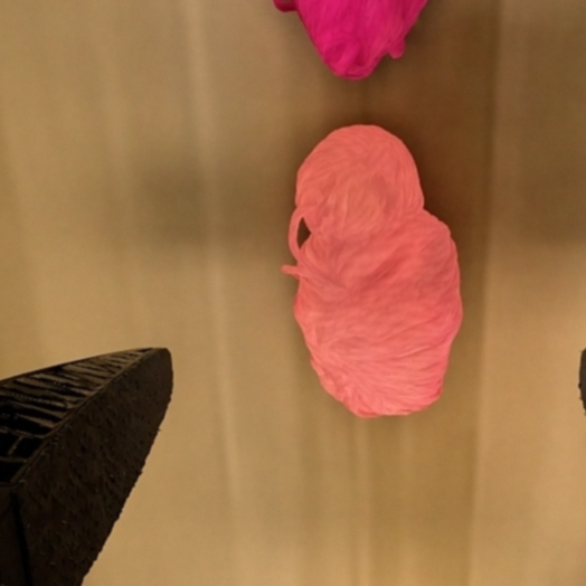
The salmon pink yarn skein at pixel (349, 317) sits 9.4 in from the camera.
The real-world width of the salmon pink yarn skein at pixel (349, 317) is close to 1.9 in.
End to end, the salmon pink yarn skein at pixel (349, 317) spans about 3.4 in.
